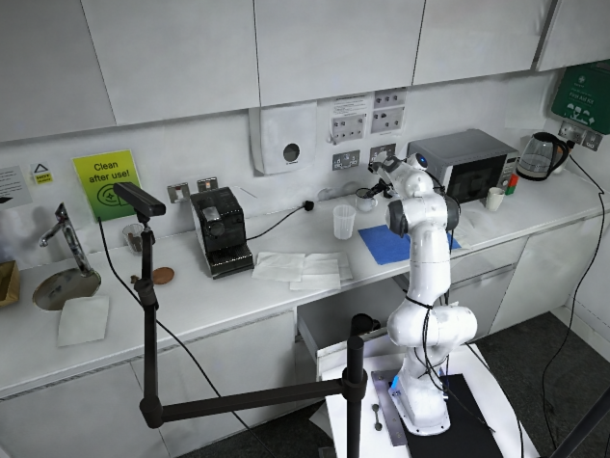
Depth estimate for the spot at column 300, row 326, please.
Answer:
1.63 meters
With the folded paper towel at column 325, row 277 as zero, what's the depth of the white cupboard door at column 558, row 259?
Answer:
0.57 meters
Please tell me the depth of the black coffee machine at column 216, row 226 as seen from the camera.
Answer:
1.51 meters
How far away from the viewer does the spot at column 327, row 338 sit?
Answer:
1.62 meters
